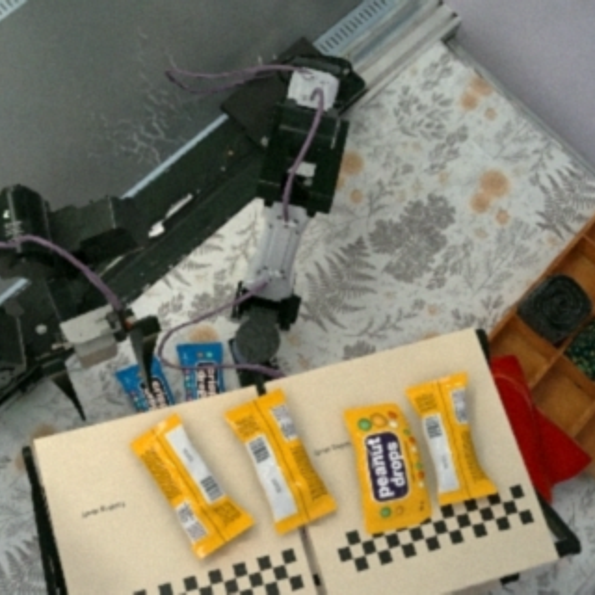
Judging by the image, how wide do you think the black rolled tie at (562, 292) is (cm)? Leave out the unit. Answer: 9
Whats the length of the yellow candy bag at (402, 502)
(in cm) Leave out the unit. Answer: 12
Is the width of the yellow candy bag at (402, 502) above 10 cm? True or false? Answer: False
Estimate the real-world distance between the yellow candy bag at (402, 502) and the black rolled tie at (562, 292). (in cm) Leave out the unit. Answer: 62
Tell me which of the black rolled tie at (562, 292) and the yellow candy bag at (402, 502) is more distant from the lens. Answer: black rolled tie
